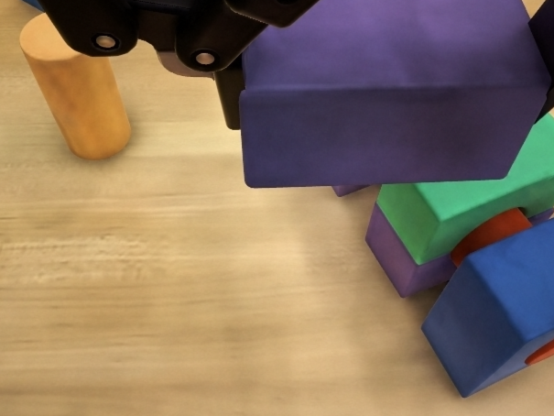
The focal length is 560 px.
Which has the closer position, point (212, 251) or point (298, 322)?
point (298, 322)

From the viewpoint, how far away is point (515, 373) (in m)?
0.258

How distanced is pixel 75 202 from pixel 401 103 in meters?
0.224

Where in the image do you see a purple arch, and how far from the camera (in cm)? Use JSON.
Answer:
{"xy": [388, 240], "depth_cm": 26.5}

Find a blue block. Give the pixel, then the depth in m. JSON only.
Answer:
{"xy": [495, 305], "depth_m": 0.196}

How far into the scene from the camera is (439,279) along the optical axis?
27.4cm

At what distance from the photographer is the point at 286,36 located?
14.1 centimetres

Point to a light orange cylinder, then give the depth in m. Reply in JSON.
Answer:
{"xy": [84, 82], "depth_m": 0.274}

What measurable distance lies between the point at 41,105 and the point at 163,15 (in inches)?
10.63

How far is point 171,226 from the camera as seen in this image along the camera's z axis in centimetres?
29.9

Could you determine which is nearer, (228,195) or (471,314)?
(471,314)

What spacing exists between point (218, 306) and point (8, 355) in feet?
0.328

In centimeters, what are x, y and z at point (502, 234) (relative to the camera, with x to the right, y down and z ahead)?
(9.5, 1.1, 23.5)

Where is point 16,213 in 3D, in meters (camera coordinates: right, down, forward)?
(-0.142, 0.003, 0.303)

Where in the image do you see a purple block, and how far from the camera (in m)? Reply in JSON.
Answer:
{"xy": [444, 108], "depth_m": 0.137}

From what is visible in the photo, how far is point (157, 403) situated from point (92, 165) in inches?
5.64

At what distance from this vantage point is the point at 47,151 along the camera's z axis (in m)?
0.326

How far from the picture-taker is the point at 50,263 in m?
0.287

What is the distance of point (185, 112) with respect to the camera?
1.126 feet

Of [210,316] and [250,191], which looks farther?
[250,191]

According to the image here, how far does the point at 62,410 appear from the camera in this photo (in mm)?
248
